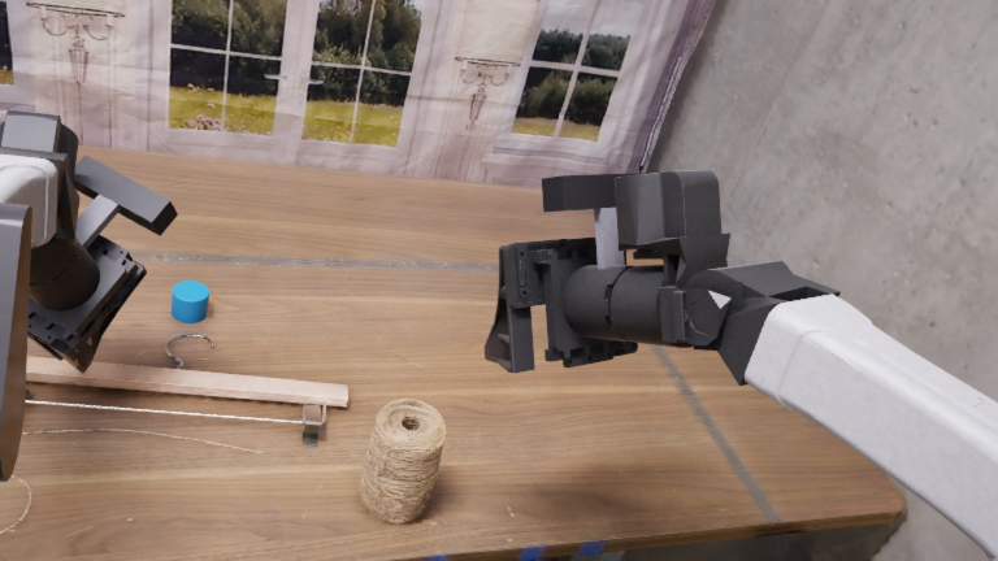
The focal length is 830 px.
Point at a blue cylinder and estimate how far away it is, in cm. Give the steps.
Pixel: (194, 301)
Edges: (190, 280), (190, 323)
Size in pixels = 323 − 280 = 43 px
Actual size ≈ 5.0 cm
Distance from the camera = focal length × actual size / size in pixels = 830 × 5.0 / 43 = 96.5 cm
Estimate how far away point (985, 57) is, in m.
0.985
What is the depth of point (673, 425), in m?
1.039
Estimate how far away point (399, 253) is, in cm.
118.8
